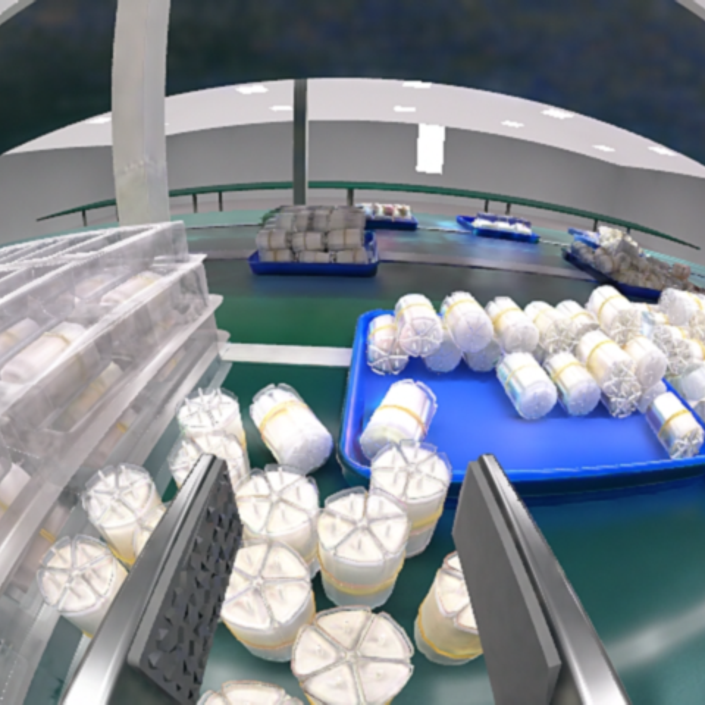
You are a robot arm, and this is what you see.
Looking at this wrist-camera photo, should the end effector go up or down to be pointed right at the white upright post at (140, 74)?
Up, in the camera frame.

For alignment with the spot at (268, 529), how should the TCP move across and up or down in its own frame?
Just 0.034 meters left and 0.057 meters down.

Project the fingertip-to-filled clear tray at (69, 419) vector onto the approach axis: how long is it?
Around 0.056 meters forward.

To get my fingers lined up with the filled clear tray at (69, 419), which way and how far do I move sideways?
Estimate: 0.135 meters left.

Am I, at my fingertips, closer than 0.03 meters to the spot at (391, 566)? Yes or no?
No.

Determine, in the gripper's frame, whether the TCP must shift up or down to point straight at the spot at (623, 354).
Move the gripper down.

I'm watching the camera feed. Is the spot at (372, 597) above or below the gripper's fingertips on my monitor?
In the photo, the spot at (372, 597) is below the gripper's fingertips.

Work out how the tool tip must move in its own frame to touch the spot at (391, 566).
It's 0.017 meters right, 0.067 meters down and 0.029 meters forward.

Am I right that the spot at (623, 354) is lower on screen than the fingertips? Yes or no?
No.

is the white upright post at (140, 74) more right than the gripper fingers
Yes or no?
No.

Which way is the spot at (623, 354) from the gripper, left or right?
The answer is right.

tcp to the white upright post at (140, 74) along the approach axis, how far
Something like 0.238 meters.

